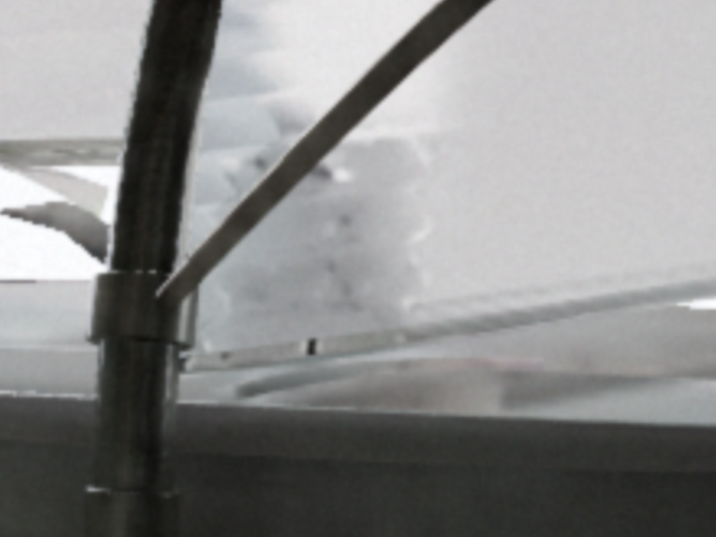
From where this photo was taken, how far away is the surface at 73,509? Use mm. 278 millimeters
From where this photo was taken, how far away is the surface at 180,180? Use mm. 223 millimeters
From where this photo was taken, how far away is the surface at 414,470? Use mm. 274 millimeters
